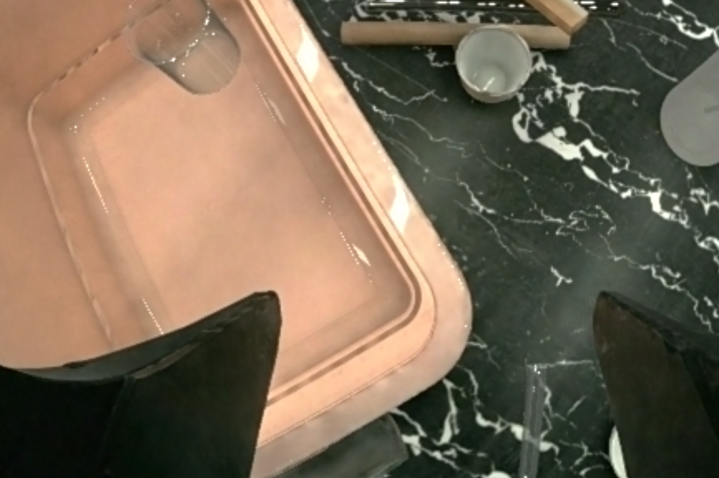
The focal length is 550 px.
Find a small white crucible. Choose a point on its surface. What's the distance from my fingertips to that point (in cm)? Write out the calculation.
Where the fingertips would meet: pixel (433, 288), depth: about 14.1 cm
Small white crucible: pixel (490, 52), depth: about 35.0 cm
Forward = object depth - fingertip depth = 35.0 - 14.1 = 20.9 cm
Right of the fingertips: about 3.8 cm
Down from the fingertips: about -10.6 cm
Straight-line distance = sqrt(forward^2 + right^2 + down^2) = sqrt(20.9^2 + 3.8^2 + (-10.6)^2) = 23.7 cm
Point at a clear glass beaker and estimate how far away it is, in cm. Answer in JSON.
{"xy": [188, 29], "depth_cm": 34.7}
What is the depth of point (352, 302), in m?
0.33
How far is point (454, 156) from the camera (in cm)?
34.8
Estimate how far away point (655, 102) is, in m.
0.35
